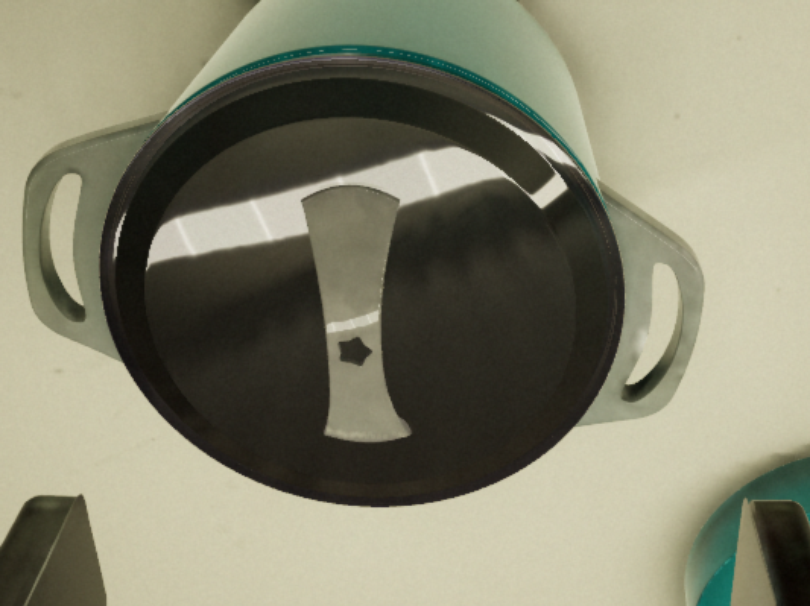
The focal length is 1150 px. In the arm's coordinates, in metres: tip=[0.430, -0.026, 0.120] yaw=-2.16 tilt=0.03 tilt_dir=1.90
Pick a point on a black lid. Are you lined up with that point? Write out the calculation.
Black lid: pixel (386, 242)
Going straight down, the gripper lands at: (445, 219)
Error right in the image ≈ -0.012 m
Error up in the image ≈ -0.002 m
Image right, in the arm's axes = (cos(yaw), sin(yaw)) = (cos(-2.16), sin(-2.16)) = (-0.556, -0.831)
Image up, in the arm's axes = (-sin(yaw), cos(yaw)) = (0.831, -0.556)
Move = error right * image right + error up * image up = -0.012 * (-0.556, -0.831) + (-0.002) * (0.831, -0.556) = (0.005, 0.011) m
Target = tip + move = (0.430, -0.026) + (0.005, 0.011) = (0.435, -0.015) m
Distance to move = sqrt(0.005^2 + 0.011^2) = 0.012 m
Lined up (within 0.02 m)? 0.012 < 0.02, so yes
